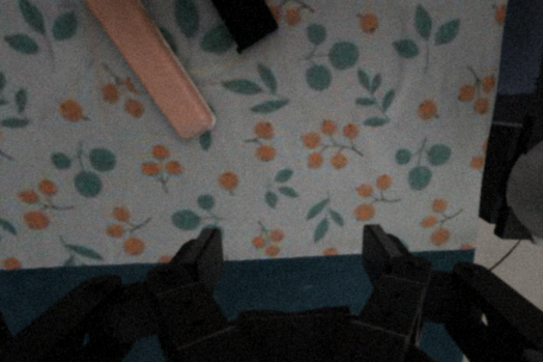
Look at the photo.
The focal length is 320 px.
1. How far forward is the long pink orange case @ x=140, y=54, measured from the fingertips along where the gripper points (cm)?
25 cm.
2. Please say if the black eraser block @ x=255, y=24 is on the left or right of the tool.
Left.
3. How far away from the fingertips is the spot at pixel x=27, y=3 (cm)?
42 cm.
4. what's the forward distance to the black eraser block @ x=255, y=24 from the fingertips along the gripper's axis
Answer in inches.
10 in.
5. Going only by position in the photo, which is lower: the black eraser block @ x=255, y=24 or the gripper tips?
The gripper tips.
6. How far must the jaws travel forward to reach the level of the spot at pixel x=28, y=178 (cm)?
27 cm.
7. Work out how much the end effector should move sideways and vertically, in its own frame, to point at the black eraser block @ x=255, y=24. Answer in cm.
4 cm left and 15 cm up.
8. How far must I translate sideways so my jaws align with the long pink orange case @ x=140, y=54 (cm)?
16 cm left.
